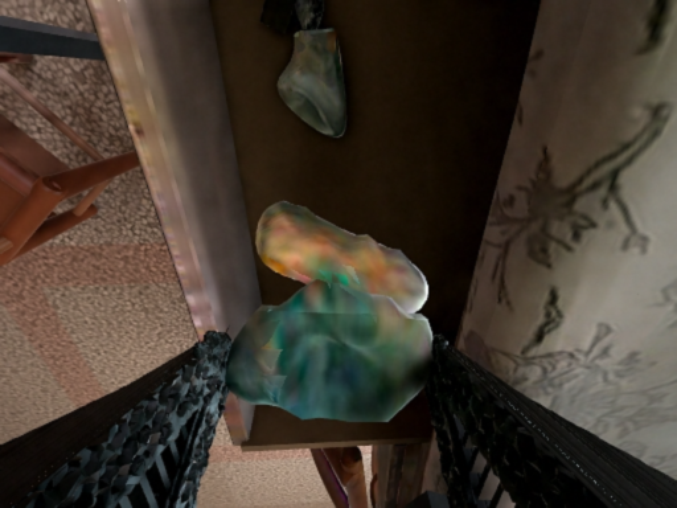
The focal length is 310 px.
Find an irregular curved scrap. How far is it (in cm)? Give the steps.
Location: (323, 90)
Edge pixels: (277, 85), (343, 82)
Apparent size = √((343 − 277)² + (85 − 82)²) = 66 px
Real size ≈ 5.9 cm
Distance = focal length × real size ÷ apparent size = 310 × 5.9 ÷ 66 = 27.7 cm
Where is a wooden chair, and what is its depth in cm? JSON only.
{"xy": [23, 197], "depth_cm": 63.3}
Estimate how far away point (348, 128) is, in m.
0.305
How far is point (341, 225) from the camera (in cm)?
35.7
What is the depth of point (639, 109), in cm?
10.1
